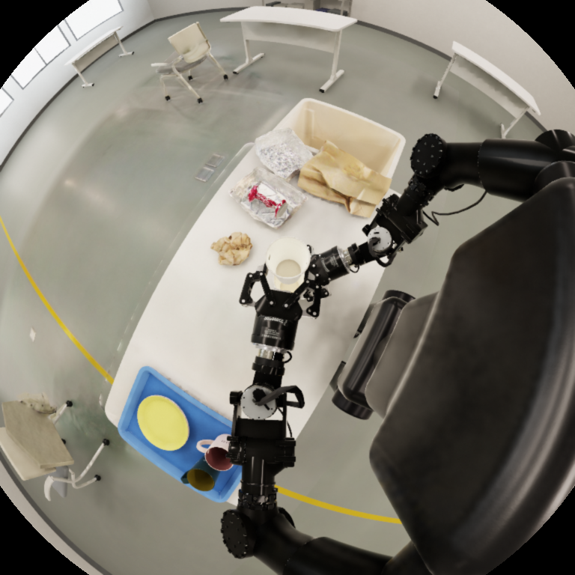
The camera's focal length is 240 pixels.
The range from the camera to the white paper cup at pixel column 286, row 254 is 49.5 cm.
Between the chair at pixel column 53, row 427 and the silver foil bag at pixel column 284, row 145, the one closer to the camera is the silver foil bag.
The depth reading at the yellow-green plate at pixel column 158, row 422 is 59.0 cm.
